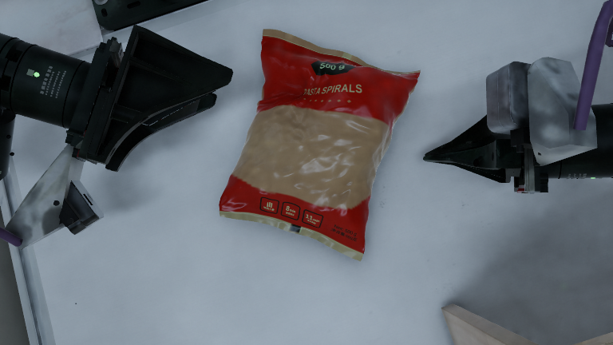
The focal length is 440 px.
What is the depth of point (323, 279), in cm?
46.1
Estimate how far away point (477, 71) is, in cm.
49.0
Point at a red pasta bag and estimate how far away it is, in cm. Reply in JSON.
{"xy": [282, 185], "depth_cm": 42.3}
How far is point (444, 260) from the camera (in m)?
0.459
